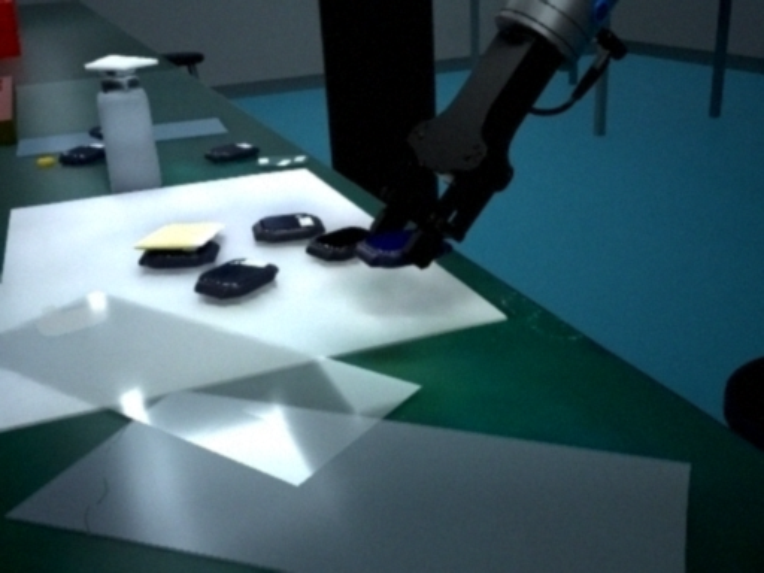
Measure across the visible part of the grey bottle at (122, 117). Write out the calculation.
Actual size ≈ 11.7 cm
Edge pixels: (110, 70), (141, 189)
Size in pixels = √((141 − 110)² + (189 − 70)²) = 123 px
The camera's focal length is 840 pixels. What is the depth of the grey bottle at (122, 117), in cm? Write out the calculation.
Depth = focal length × actual size ÷ size in pixels = 840 × 11.7 ÷ 123 = 79.9 cm
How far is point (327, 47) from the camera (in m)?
0.936
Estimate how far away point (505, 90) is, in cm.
48.8
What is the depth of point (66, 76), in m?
1.648
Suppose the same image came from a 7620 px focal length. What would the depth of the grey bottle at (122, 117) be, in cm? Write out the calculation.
Depth = focal length × actual size ÷ size in pixels = 7620 × 11.7 ÷ 123 = 724.8 cm
